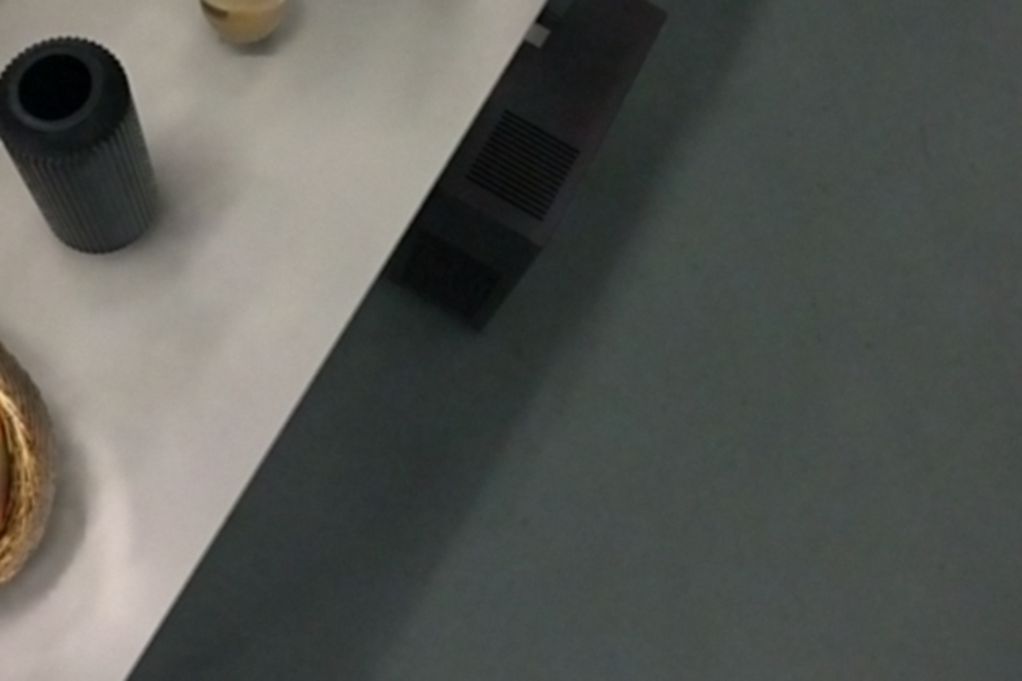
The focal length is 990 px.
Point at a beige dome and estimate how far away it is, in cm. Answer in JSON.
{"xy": [227, 4], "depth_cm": 82.2}
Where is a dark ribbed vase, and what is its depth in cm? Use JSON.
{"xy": [82, 164], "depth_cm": 63.3}
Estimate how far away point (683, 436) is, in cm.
155.2
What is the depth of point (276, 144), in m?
0.840
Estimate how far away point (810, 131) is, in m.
1.798
